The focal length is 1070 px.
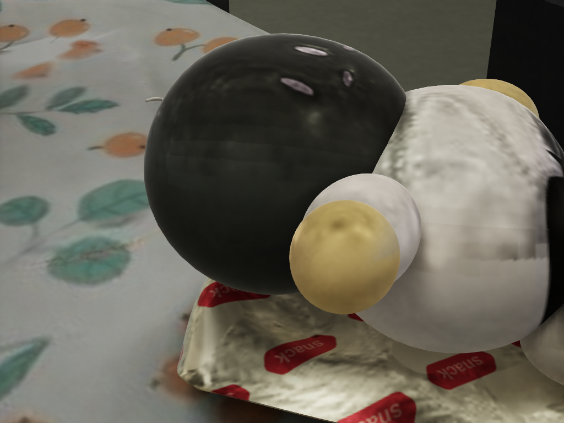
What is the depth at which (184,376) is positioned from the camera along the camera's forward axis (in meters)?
0.327

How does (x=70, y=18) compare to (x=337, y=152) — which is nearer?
(x=337, y=152)

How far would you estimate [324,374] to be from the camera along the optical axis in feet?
1.044

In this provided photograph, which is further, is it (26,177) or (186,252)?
(26,177)

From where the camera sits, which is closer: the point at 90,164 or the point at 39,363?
the point at 39,363

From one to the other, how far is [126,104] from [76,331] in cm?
15.7

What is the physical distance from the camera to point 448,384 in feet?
1.034

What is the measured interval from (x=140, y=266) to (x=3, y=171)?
0.093 metres

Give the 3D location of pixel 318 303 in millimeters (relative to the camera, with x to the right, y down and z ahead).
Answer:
(8, 21, 242)

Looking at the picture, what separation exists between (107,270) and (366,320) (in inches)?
5.40

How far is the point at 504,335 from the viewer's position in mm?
289

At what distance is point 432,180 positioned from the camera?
286mm

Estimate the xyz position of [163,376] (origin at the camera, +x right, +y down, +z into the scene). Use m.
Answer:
(-0.040, 0.055, 0.359)

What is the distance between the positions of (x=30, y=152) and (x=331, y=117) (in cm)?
22.1

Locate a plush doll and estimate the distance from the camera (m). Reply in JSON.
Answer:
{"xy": [387, 222], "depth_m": 0.247}

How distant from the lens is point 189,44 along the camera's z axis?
0.549 metres

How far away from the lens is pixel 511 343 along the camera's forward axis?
33.4cm

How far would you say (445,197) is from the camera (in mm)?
283
